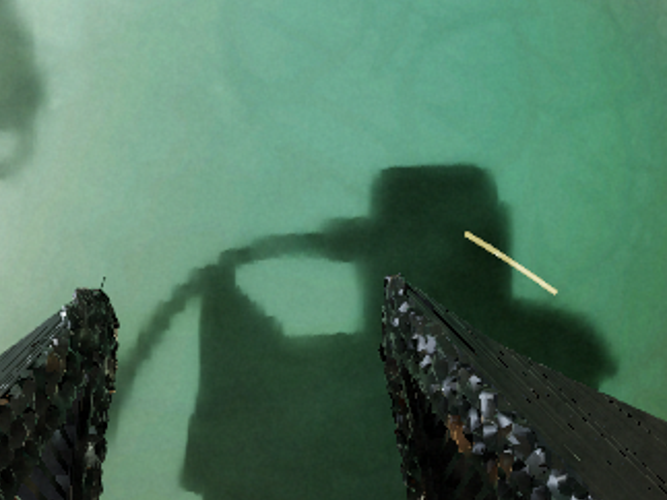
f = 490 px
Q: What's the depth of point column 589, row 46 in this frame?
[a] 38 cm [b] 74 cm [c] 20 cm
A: [c] 20 cm
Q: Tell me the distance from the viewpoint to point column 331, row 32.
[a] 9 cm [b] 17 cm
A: [b] 17 cm
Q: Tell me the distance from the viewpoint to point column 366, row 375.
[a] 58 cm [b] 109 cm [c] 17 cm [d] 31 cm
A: [c] 17 cm
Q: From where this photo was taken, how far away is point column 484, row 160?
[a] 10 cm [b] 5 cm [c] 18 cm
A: [c] 18 cm
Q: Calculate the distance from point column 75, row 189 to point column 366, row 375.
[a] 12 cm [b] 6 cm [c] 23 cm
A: [a] 12 cm
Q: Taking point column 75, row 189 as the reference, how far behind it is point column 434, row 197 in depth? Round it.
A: 2 cm
